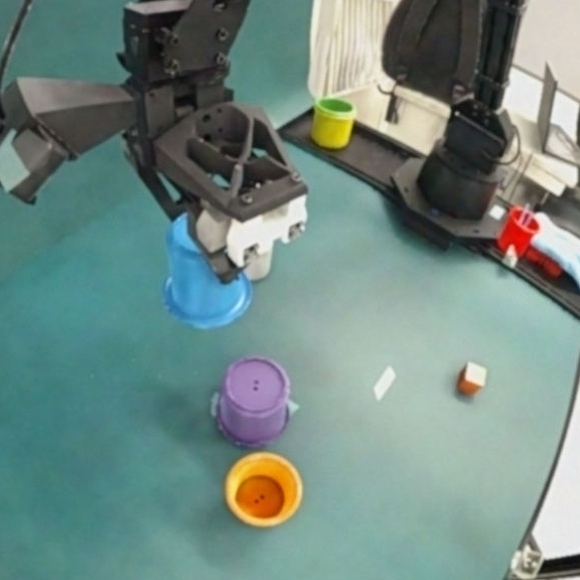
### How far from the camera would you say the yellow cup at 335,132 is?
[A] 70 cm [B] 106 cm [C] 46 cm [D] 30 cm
A

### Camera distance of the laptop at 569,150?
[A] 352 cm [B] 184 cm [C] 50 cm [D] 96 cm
D

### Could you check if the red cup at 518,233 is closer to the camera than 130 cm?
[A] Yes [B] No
A

